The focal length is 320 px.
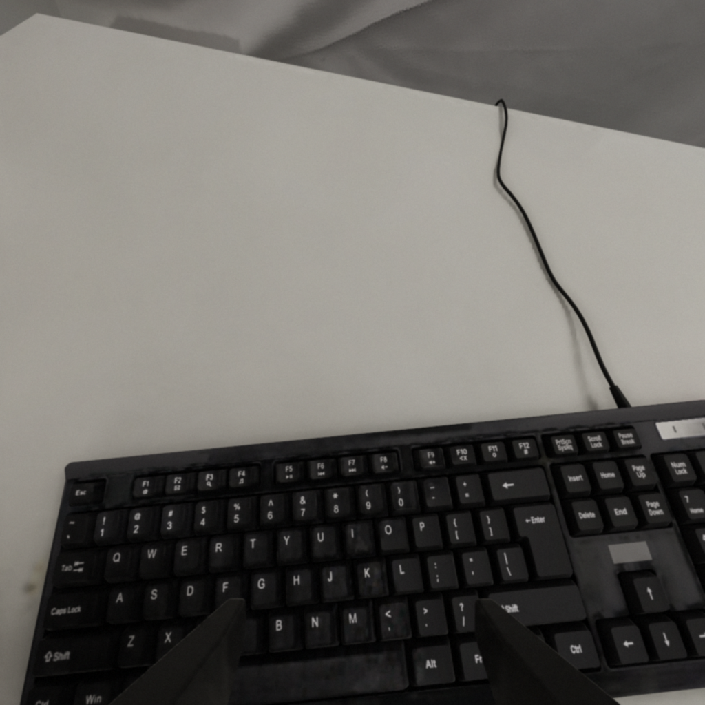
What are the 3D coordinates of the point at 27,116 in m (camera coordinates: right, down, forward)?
(-0.400, -0.291, 0.390)

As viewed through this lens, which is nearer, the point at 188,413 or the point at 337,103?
the point at 188,413

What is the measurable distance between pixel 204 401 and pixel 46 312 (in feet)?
0.57

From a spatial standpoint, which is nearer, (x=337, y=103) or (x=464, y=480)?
(x=464, y=480)

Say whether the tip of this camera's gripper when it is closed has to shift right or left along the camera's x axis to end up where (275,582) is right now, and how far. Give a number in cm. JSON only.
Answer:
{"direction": "left", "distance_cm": 4.4}

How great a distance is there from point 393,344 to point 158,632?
218 mm

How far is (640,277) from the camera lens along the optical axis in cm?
26.7

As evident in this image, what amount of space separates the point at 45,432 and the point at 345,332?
23.3 cm

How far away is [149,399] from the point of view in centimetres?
23.8

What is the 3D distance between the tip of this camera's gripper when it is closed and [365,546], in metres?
0.10

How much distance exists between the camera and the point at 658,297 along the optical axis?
0.26m

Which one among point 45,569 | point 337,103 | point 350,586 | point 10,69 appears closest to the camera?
point 350,586

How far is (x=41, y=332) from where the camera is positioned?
265 mm

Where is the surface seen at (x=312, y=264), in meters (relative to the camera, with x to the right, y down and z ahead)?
(-0.036, -0.079, 0.284)

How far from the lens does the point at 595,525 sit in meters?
0.17

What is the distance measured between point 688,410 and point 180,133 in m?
0.53

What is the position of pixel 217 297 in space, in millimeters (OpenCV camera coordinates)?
(-116, -47, 273)

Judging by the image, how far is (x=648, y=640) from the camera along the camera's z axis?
158 millimetres

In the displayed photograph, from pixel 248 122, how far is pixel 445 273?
11.79 inches

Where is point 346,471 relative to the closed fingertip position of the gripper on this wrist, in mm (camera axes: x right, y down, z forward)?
(-6, 2, 106)

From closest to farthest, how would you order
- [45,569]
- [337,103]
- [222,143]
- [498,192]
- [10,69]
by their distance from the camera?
[45,569], [498,192], [222,143], [337,103], [10,69]

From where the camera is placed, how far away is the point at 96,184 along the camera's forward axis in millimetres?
336

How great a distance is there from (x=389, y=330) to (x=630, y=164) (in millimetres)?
313

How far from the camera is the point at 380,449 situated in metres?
0.20

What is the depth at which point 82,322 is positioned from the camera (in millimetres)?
268

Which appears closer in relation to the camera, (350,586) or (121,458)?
(350,586)

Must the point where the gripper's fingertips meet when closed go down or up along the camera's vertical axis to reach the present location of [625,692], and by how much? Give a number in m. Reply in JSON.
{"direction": "down", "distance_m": 0.100}
